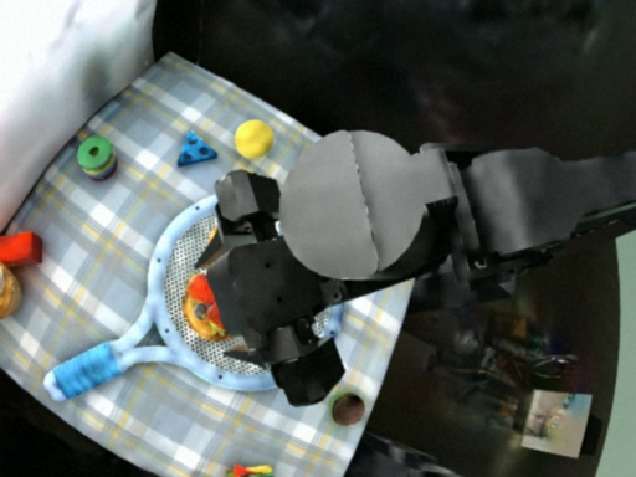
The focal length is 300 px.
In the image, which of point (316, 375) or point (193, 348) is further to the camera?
point (193, 348)

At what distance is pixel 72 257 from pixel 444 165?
1.187 feet

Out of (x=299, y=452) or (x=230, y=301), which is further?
(x=299, y=452)

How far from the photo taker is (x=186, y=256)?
30.9 centimetres

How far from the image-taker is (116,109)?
1.064 ft

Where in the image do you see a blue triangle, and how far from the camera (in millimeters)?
(186, 162), 338 millimeters

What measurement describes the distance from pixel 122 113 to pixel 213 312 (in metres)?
0.303

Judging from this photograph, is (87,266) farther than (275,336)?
Yes

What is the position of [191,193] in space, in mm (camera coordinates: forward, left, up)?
(340, 151, 54)

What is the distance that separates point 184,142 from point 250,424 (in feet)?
1.133

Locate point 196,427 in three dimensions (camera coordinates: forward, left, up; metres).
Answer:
(0.267, 0.131, -0.205)

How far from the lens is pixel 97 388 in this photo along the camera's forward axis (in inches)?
9.30

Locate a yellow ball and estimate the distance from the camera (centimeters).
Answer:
(247, 136), 34.1 centimeters

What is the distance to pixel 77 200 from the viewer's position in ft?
0.917

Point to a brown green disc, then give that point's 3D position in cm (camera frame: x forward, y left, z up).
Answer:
(349,414), at (32.3, -3.8, -21.2)

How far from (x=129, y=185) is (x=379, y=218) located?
32.5cm

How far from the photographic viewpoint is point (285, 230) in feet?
0.388

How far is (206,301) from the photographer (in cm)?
24.7

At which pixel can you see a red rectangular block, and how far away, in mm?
(20, 244), 216 mm

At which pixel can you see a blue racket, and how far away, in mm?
(155, 309), 273 mm

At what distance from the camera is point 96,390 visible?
23.5cm

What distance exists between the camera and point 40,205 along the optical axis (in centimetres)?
25.7
